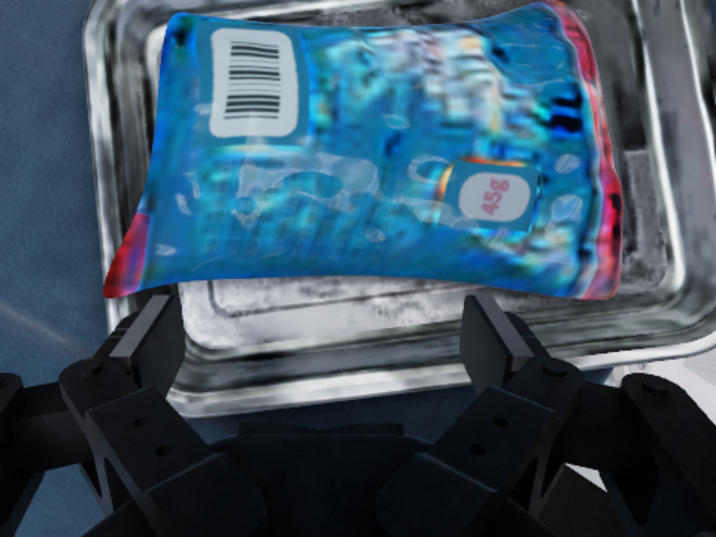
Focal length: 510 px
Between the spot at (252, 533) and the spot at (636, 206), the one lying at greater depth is the spot at (636, 206).
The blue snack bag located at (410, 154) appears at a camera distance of 18.5cm.
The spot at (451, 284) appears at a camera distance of 21.7cm.
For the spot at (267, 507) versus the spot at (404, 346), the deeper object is the spot at (404, 346).
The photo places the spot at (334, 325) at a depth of 21.4cm.
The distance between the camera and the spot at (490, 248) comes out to 19.1cm.
